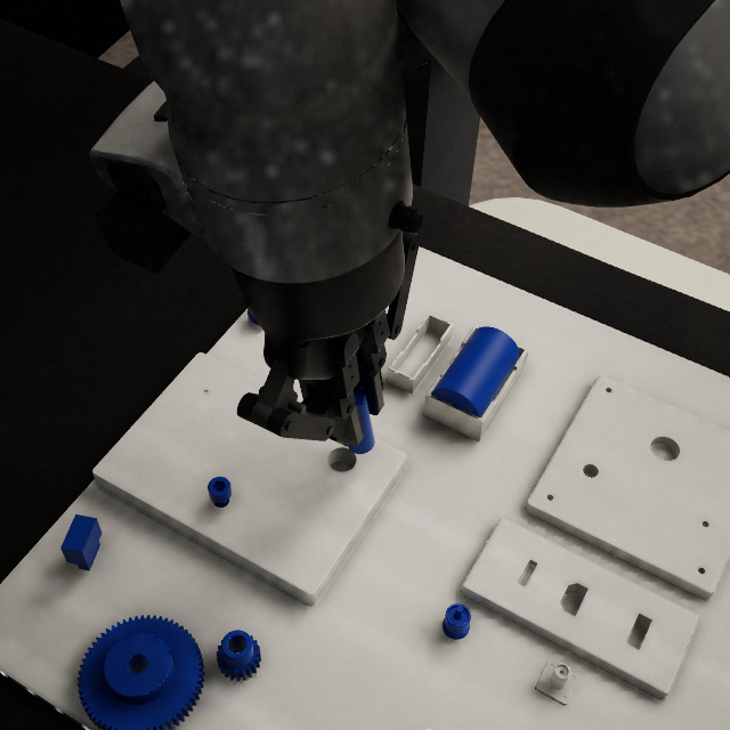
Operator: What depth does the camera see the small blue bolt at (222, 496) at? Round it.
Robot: 56 cm
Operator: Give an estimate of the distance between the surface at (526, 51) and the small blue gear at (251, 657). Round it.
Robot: 35 cm
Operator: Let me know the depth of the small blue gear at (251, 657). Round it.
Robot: 52 cm
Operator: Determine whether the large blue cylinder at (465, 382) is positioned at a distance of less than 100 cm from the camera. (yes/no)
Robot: Yes
